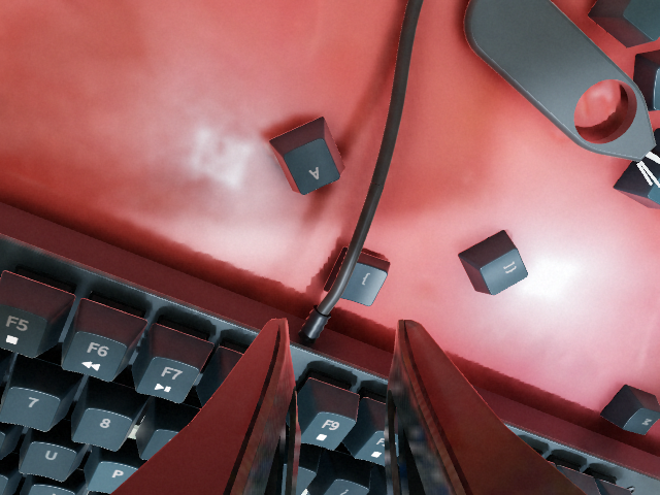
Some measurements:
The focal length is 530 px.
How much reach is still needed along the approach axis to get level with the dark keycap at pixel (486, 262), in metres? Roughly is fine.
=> 0.07 metres in the pointing direction.
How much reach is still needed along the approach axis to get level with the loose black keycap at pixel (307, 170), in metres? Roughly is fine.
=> 0.07 metres in the pointing direction.
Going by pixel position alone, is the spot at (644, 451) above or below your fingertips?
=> The spot at (644, 451) appears below the fingertips in the 2D image.
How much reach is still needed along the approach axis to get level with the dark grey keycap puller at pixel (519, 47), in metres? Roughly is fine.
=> 0.08 metres in the pointing direction.
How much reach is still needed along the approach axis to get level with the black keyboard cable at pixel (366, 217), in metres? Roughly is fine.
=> 0.06 metres in the pointing direction.
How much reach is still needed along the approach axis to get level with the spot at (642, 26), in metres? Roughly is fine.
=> 0.09 metres in the pointing direction.
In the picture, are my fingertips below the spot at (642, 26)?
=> Yes.
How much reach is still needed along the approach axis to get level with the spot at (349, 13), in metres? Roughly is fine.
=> 0.09 metres in the pointing direction.
